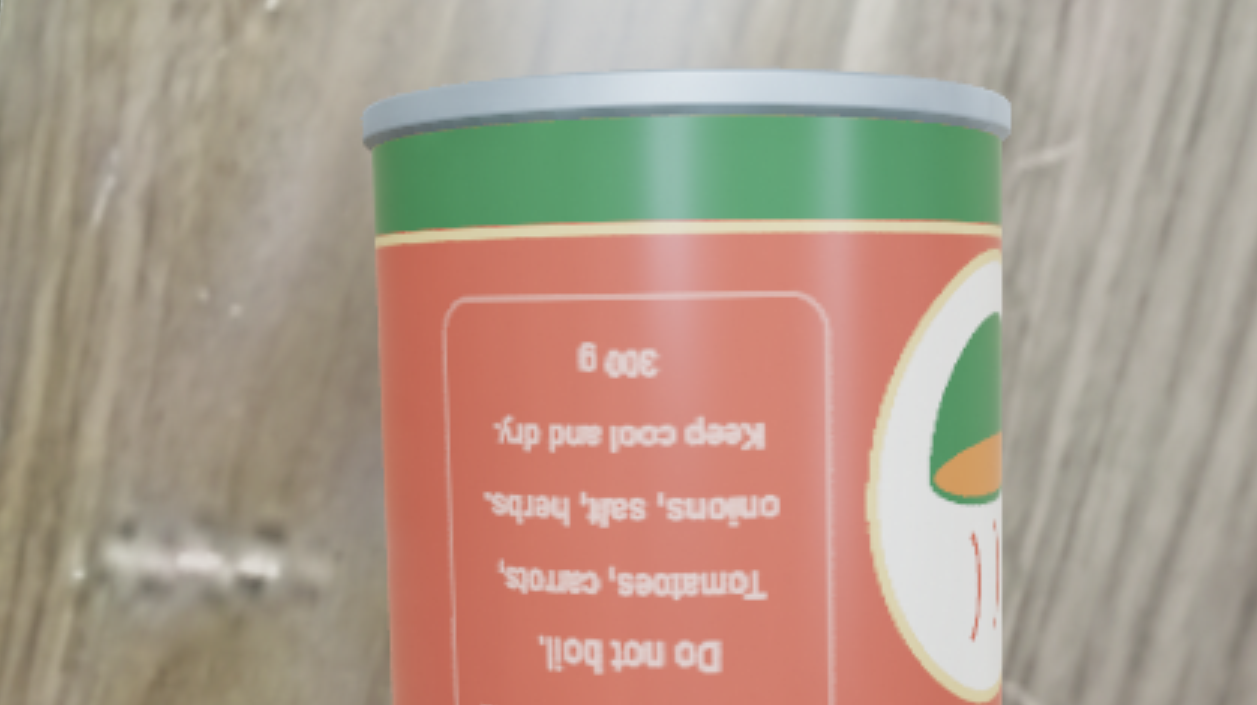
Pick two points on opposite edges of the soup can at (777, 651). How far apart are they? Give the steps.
Real size: about 5.9 cm
Opposite edges: (390, 651), (1002, 651)
Size in pixels = 1002 - 390 = 612 px
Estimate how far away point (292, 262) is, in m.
0.187
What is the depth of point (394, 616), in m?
0.143
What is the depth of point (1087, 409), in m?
0.188
